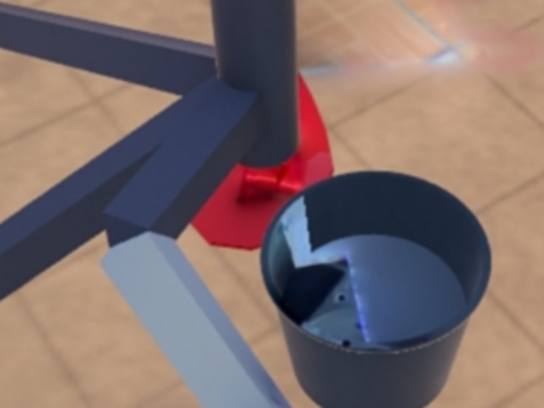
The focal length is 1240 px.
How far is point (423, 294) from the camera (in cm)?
171.2
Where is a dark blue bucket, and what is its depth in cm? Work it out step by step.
Location: (396, 258)
Endpoints: (315, 402), (411, 176)
Span in the image = √((411 − 315)² + (402 − 176)²) = 246 px
True span ≈ 33.7 cm
Distance = focal length × true span ÷ span in the image = 1240 × 33.7 ÷ 246 = 169.9 cm
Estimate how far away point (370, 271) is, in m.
1.740
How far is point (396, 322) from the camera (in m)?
1.683
